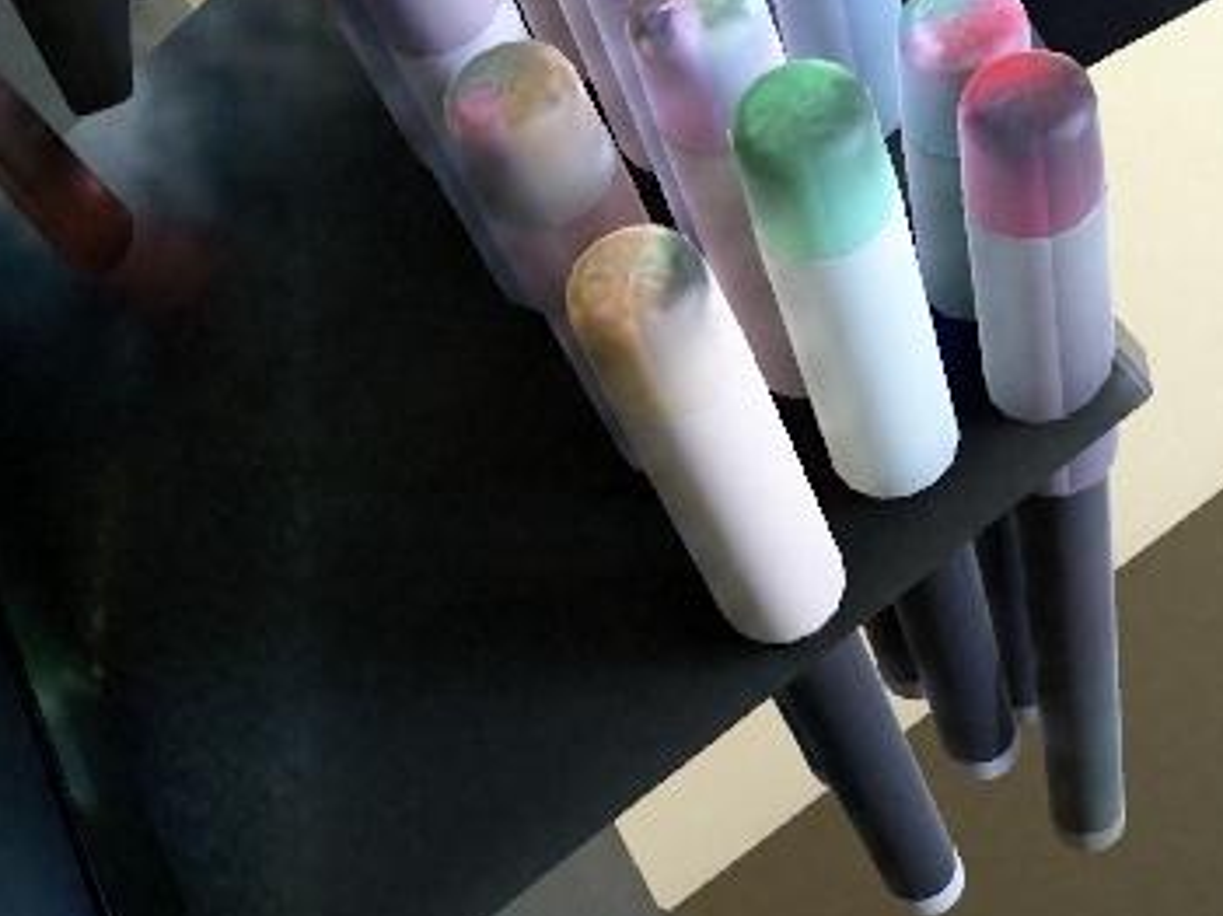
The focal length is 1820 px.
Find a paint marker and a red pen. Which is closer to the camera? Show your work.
Paint marker: pixel (1053, 197), depth ≈ 15.3 cm
Red pen: pixel (1, 152), depth ≈ 22.7 cm
Comparison: 15.3 < 22.7
Answer: paint marker
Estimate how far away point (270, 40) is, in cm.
24.9
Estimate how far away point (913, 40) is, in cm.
15.6
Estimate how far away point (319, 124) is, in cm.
24.0
